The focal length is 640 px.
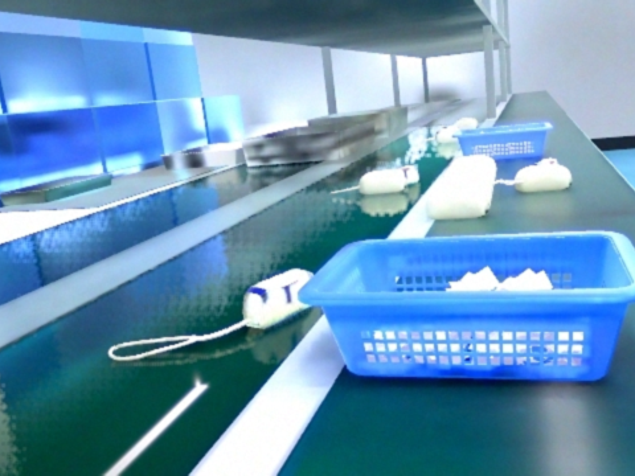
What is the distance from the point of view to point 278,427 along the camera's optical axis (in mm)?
409

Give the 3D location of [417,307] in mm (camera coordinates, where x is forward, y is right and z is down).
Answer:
(427, 67, 46)

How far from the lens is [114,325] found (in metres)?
0.66

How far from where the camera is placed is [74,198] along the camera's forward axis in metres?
1.70

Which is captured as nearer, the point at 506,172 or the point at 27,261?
the point at 27,261

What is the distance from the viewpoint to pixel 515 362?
0.42m

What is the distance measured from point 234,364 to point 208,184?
4.105ft

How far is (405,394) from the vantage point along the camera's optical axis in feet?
1.42

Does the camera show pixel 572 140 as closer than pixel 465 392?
No

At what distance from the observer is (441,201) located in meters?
0.95

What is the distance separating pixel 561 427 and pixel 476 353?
0.253 ft

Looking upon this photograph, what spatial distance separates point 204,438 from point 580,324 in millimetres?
249

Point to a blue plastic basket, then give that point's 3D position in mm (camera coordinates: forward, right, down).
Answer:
(353, 284), at (533, 30, 39)

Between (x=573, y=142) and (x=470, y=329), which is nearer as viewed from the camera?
(x=470, y=329)

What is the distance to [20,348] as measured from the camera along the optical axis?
623 millimetres

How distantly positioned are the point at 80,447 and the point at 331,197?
2.977 feet

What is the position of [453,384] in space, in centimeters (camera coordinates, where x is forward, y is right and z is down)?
(43.8, 9.3, 10.1)

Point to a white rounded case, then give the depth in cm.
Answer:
[539,175], 107.5 cm

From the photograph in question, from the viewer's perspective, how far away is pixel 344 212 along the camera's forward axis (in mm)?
1115
